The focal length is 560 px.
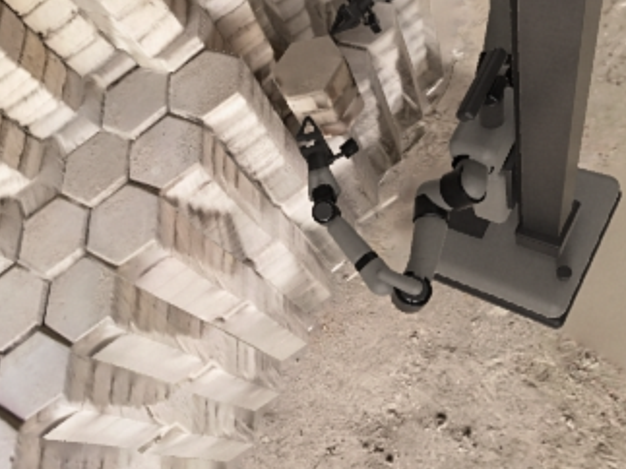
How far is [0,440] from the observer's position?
1.14 meters

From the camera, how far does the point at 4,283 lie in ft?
4.29

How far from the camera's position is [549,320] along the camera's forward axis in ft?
5.63

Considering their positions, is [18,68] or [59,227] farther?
[59,227]

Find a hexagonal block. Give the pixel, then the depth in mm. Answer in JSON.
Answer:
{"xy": [318, 80], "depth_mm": 1544}

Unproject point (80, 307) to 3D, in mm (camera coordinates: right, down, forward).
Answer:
(-528, 165, 1227)

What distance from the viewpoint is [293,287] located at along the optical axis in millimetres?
1884

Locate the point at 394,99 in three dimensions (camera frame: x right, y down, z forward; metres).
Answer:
(0.290, -0.489, 2.076)

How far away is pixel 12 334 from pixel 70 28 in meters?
0.74

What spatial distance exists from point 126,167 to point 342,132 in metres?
0.67

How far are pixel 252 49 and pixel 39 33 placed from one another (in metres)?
0.58

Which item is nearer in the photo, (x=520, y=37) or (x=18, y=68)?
(x=520, y=37)

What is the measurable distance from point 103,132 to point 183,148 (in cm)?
25.6

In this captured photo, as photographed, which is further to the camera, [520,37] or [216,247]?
[216,247]

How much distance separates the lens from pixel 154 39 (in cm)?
135.2

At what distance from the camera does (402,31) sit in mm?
1999

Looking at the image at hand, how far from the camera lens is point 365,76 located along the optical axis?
1.78m

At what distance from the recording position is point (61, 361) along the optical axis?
1180 mm
